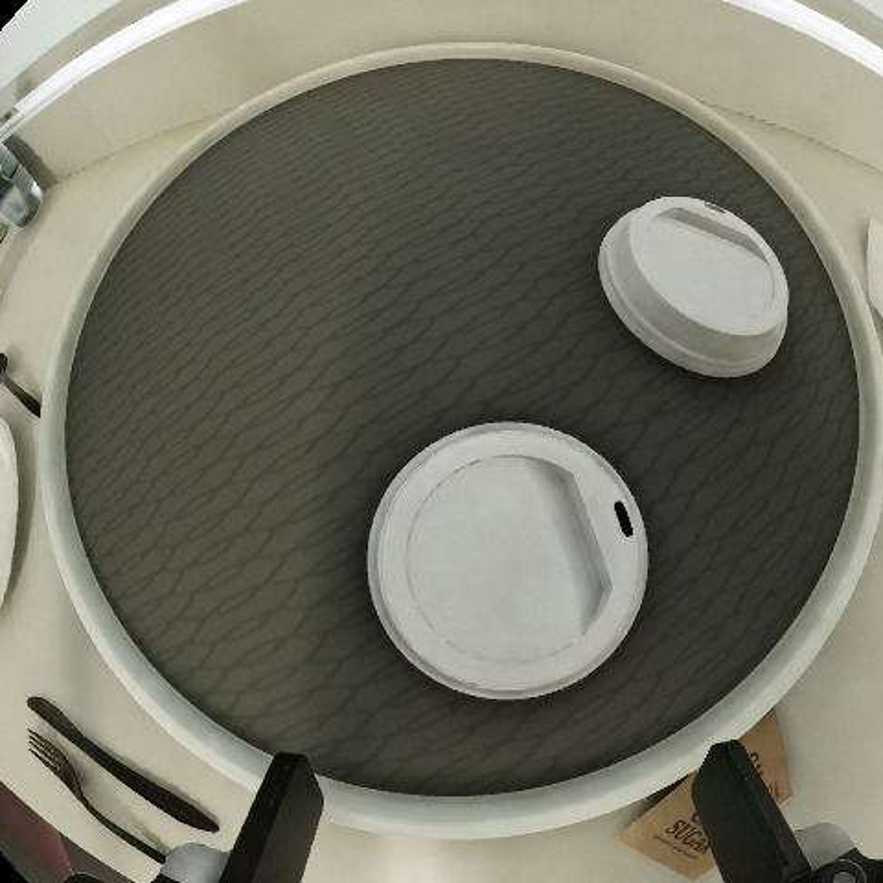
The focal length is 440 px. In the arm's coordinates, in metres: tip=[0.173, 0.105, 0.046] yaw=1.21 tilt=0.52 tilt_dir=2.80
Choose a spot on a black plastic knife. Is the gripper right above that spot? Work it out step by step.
Black plastic knife: pixel (166, 799)
Spot straight below the gripper: (504, 699)
Error right in the picture ≈ -0.159 m
Error up in the picture ≈ -0.086 m
Picture right, in the arm's axes = (cos(yaw), sin(yaw)) = (cos(1.21), sin(1.21)) = (0.353, 0.936)
Picture up, in the arm's axes = (-sin(yaw), cos(yaw)) = (-0.936, 0.353)
Move = error right × picture right + error up × picture up = -0.159 × (0.353, 0.936) + (-0.086) × (-0.936, 0.353) = (0.024, -0.179) m
Goal = tip + move = (0.173, 0.105) + (0.024, -0.179) = (0.197, -0.074) m
Distance to move = √(0.024² + (-0.179)²) = 0.181 m
Lined up (within 0.02 m)? 0.181 ≥ 0.02, so no
